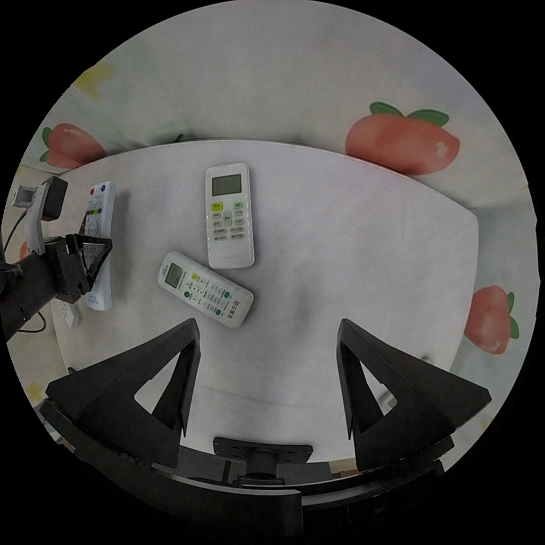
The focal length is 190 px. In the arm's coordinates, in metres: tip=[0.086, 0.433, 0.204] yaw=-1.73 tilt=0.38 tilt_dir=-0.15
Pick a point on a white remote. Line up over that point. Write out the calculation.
White remote: at (230, 245)
Going straight down, the gripper lands at: (270, 286)
Offset right in the picture ≈ -0.046 m
Offset up in the picture ≈ 0.051 m
Picture right, in the arm's axes = (cos(yaw), sin(yaw)) = (cos(-1.73), sin(-1.73)) = (-0.159, -0.987)
Picture up, in the arm's axes = (-sin(yaw), cos(yaw)) = (0.987, -0.159)
Move = offset right * picture right + offset up * picture up = -0.046 * (-0.159, -0.987) + 0.051 * (0.987, -0.159) = (0.058, 0.037) m
Target = tip + move = (0.086, 0.433) + (0.058, 0.037) = (0.144, 0.470) m
Distance to move = sqrt(0.058^2 + 0.037^2) = 0.069 m
Lined up to begin with (within 0.02 m)? 0.069 >= 0.02, so no
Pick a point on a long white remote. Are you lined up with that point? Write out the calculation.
Long white remote: at (96, 212)
Going straight down, the gripper lands at: (270, 286)
Offset right in the picture ≈ -0.234 m
Offset up in the picture ≈ 0.106 m
Picture right, in the arm's axes = (cos(yaw), sin(yaw)) = (cos(-1.73), sin(-1.73)) = (-0.159, -0.987)
Picture up, in the arm's axes = (-sin(yaw), cos(yaw)) = (0.987, -0.159)
Move = offset right * picture right + offset up * picture up = -0.234 * (-0.159, -0.987) + 0.106 * (0.987, -0.159) = (0.142, 0.214) m
Target = tip + move = (0.086, 0.433) + (0.142, 0.214) = (0.228, 0.647) m
Distance to move = sqrt(0.142^2 + 0.214^2) = 0.257 m
Lined up (within 0.02 m)? 0.257 >= 0.02, so no
